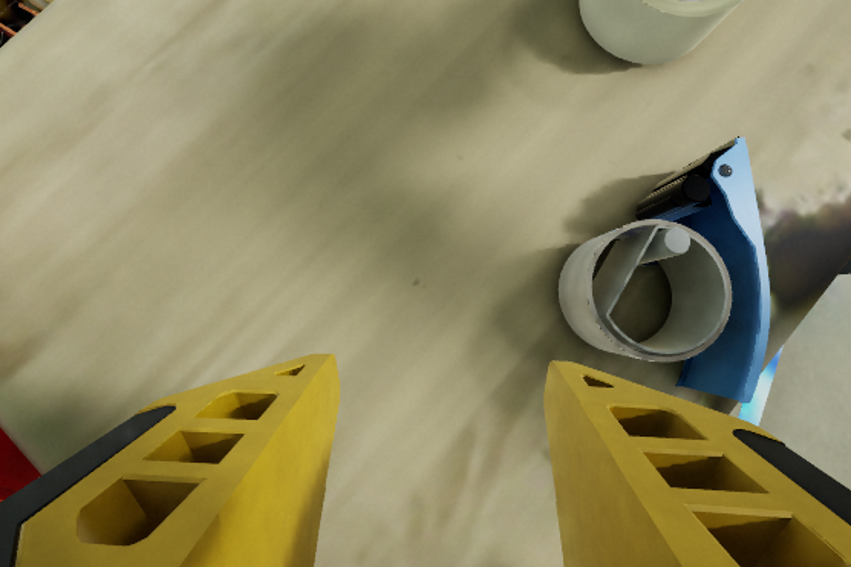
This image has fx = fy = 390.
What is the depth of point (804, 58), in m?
0.301
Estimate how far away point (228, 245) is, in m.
0.288
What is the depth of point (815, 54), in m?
0.301
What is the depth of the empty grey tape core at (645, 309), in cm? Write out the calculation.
Actual span: about 8.0 cm
Edge pixels: (645, 221), (645, 359)
Span in the image = 359 - 221 = 138 px
Depth = focal length * actual span / span in the image = 390 * 8.0 / 138 = 22.6 cm
